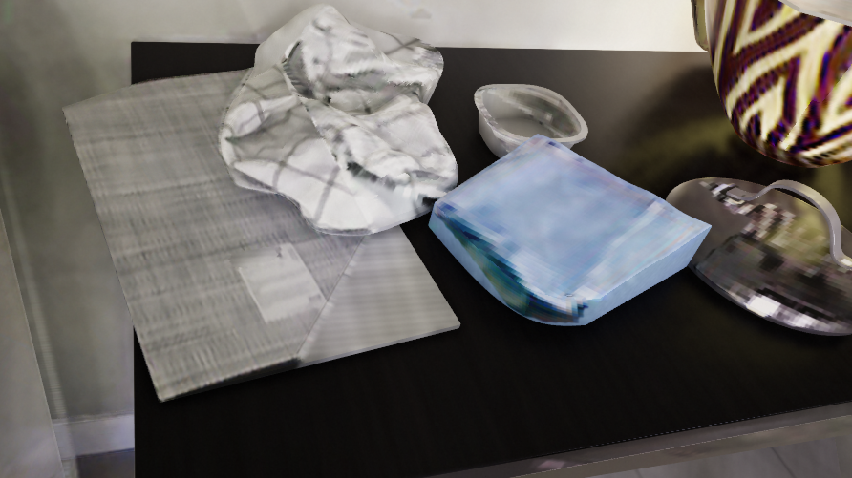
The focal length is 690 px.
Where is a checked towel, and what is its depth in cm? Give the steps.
Pixel: (287, 131)
Edge pixels: (243, 85), (458, 170)
Apparent size = sqrt((458 - 243)^2 + (170 - 85)^2) = 231 px
Real size ≈ 18.9 cm
Distance from the camera = focal length * real size / apparent size = 690 * 18.9 / 231 = 56.5 cm
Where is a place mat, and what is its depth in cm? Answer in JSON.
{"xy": [187, 232], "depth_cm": 47.1}
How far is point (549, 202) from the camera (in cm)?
50.2
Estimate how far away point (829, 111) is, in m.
0.57
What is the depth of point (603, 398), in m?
0.42
